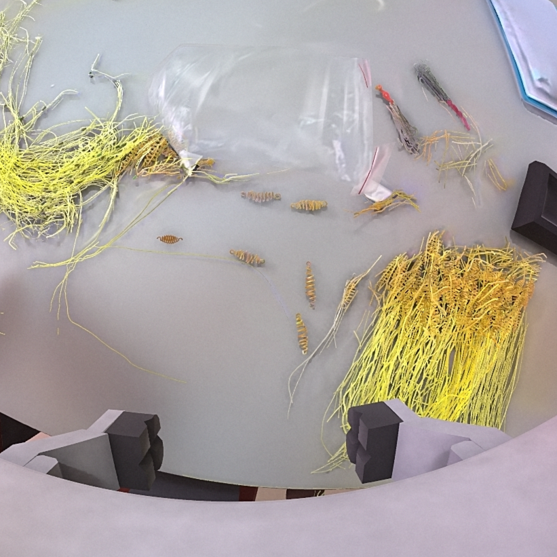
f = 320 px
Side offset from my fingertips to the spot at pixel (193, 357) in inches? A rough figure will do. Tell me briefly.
Looks like 2 in to the left.
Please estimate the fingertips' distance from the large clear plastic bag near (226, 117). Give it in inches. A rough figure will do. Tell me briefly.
roughly 9 in
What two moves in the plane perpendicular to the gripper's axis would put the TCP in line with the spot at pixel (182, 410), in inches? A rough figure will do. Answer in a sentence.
Go 2 in to the left and 3 in down.
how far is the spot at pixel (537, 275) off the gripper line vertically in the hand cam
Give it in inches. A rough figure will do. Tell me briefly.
1 in up in the wrist view.
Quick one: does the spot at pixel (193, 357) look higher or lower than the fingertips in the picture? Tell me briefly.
In the picture, the spot at pixel (193, 357) appears higher than the fingertips.
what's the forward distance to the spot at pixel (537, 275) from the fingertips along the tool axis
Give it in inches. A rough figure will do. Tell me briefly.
7 in or so.
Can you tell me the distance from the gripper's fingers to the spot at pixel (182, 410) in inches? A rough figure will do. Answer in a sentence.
It measures 8 in.
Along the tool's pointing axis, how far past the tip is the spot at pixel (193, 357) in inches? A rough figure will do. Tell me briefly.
About 7 in along the axis.
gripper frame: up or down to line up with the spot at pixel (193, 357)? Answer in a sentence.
Move the gripper down.
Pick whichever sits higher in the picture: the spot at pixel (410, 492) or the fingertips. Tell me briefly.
In the picture, the fingertips appear higher than the spot at pixel (410, 492).
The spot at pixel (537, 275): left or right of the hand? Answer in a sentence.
The answer is right.
